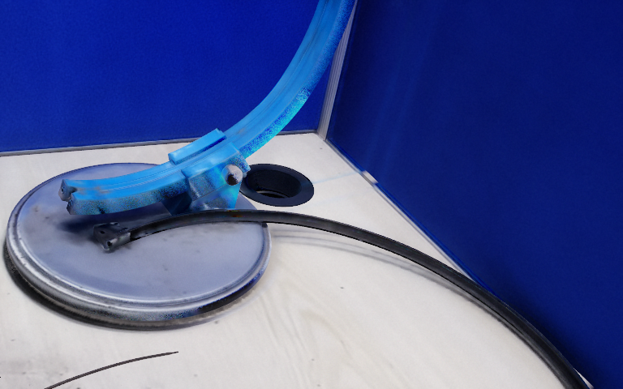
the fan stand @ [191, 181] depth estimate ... 52.4 centimeters
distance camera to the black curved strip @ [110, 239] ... 49.1 centimeters
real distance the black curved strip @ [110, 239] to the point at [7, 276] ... 7.3 centimeters
